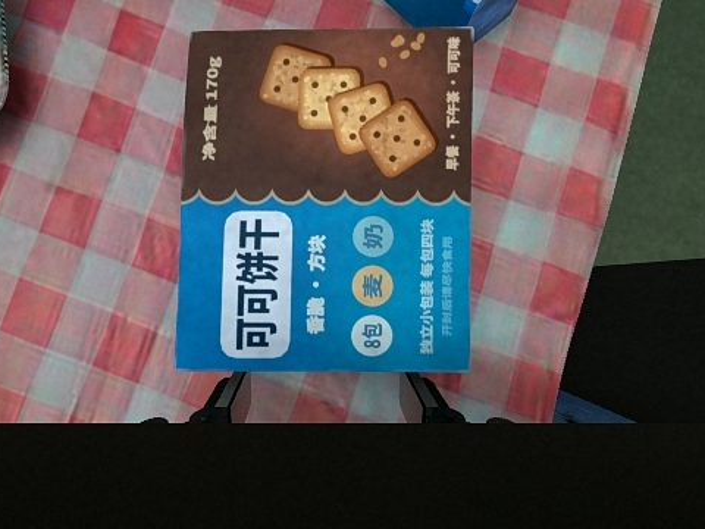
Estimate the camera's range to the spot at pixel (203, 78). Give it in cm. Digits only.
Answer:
14.7
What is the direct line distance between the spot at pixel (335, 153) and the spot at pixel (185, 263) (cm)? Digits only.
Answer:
8.6
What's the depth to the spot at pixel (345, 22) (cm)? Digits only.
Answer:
21.1
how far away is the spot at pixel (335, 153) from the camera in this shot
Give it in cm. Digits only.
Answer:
15.2
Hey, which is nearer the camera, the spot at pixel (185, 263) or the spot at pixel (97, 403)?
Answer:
spot at pixel (185, 263)
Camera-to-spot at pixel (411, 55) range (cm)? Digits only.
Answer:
15.6
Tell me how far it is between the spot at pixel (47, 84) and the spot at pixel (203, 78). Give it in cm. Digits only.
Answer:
13.3
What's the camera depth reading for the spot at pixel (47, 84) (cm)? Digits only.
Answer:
18.9
